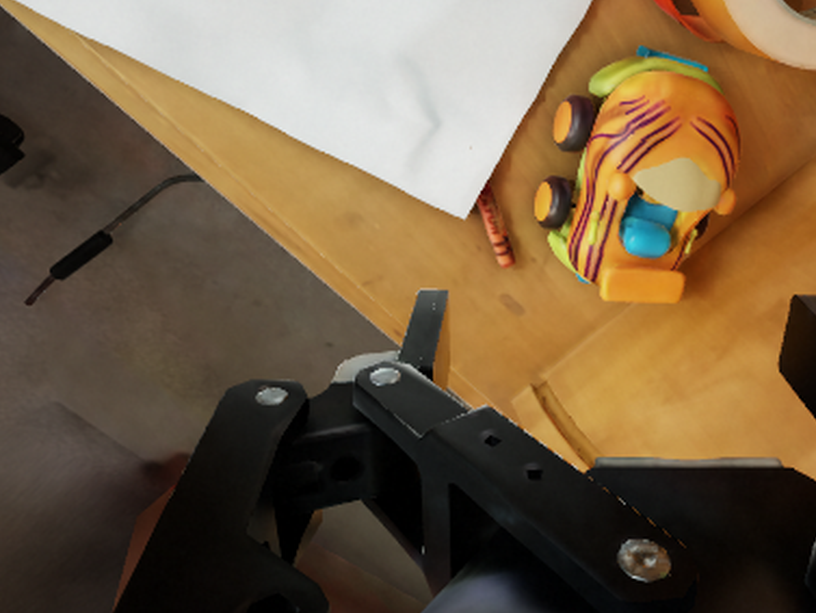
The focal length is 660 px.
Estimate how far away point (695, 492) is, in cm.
9.4
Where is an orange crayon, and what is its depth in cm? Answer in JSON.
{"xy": [496, 239], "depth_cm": 36.6}
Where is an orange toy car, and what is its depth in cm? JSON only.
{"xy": [676, 146], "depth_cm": 31.1}
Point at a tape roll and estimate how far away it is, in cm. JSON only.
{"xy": [754, 14], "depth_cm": 29.4}
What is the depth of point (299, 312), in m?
1.165
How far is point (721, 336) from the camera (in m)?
0.361
